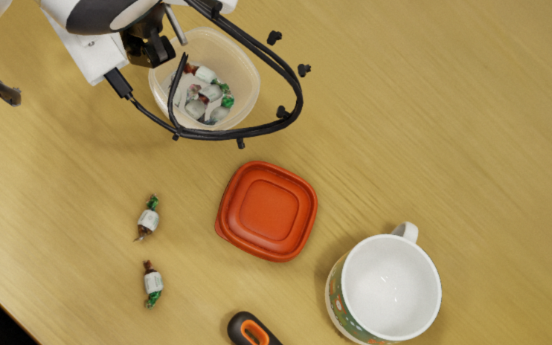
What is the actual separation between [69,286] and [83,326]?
0.05m

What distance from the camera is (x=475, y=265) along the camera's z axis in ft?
3.94

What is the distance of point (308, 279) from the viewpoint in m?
1.13

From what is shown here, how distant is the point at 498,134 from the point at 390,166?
17.0 centimetres

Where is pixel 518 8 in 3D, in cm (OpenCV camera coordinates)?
(34.2, -23.2, 135.4)

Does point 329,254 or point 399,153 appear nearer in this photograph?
point 329,254

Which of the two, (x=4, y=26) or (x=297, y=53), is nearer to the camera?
(x=4, y=26)

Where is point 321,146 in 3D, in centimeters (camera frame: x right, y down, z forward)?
(5.7, -3.3, 119.3)

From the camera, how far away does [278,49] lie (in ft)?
4.00

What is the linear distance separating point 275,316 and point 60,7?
526mm

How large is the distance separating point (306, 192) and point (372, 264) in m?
0.12

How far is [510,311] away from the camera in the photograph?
1.19m

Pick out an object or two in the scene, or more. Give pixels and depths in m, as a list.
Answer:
- candies [205,76]: 1.152 m
- candy [149,216]: 1.083 m
- mug [365,297]: 1.135 m
- red lid [277,196]: 1.146 m

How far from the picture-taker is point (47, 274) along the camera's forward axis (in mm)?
1044

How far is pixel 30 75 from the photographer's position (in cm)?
111.2

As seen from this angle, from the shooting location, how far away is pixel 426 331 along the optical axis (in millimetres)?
1153

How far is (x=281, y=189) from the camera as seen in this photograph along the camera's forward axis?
115.1 cm

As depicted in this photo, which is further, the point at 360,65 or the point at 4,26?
the point at 360,65
